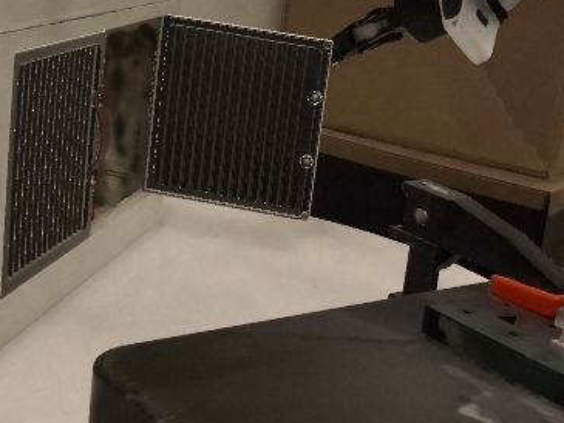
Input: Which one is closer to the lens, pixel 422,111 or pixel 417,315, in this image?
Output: Pixel 417,315
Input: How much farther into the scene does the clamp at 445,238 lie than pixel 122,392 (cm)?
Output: About 12.8 cm
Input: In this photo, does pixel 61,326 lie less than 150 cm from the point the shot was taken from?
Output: Yes
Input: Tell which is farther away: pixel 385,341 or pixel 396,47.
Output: Pixel 396,47
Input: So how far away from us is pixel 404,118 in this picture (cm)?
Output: About 184.2 cm
